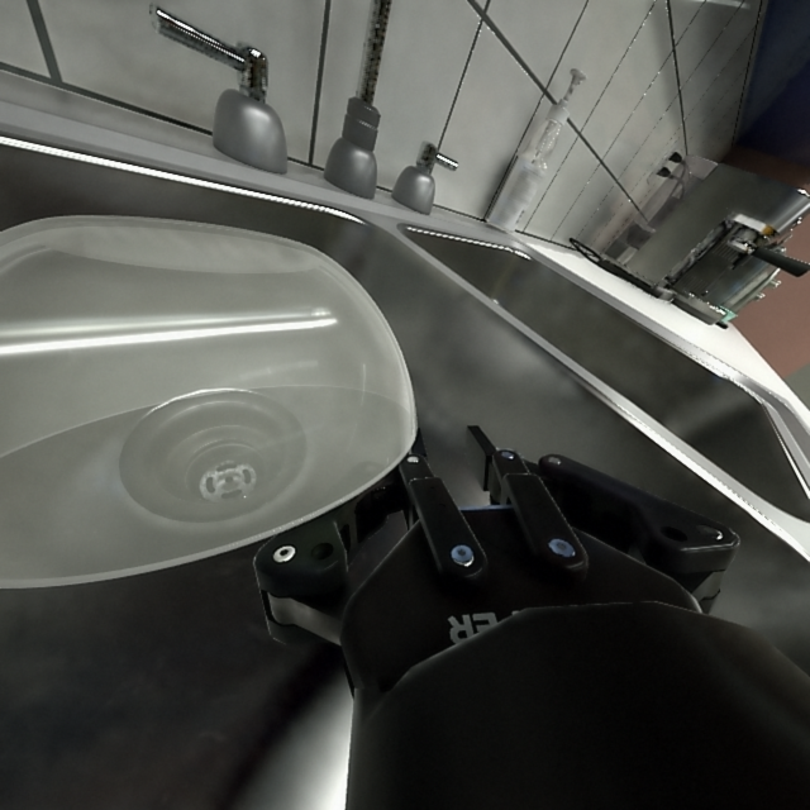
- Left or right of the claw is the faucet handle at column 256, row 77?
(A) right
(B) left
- B
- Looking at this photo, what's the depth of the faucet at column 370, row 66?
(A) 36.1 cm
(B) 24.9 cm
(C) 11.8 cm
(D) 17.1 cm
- B
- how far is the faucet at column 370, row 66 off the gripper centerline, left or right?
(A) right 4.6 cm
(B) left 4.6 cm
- B
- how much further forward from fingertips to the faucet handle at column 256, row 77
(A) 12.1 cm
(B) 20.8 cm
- A
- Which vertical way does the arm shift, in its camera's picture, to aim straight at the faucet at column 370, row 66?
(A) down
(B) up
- B
